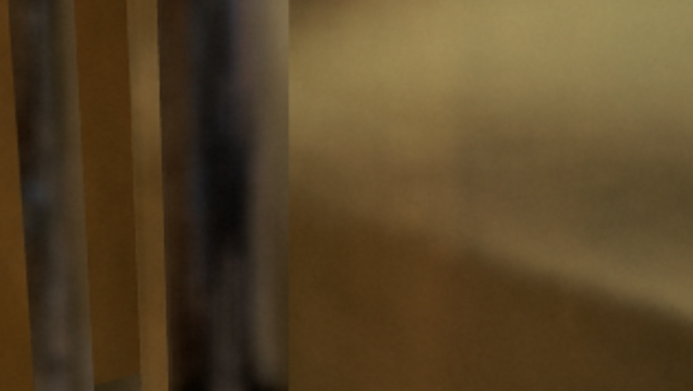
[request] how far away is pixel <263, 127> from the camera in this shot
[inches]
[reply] 5 inches
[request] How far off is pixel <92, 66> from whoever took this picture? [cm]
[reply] 29 centimeters
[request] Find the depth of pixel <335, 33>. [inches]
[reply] 6 inches
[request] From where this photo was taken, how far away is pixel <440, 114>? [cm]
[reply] 14 centimeters
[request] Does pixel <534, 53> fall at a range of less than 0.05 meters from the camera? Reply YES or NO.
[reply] NO
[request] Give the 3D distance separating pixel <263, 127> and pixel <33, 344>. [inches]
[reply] 6 inches
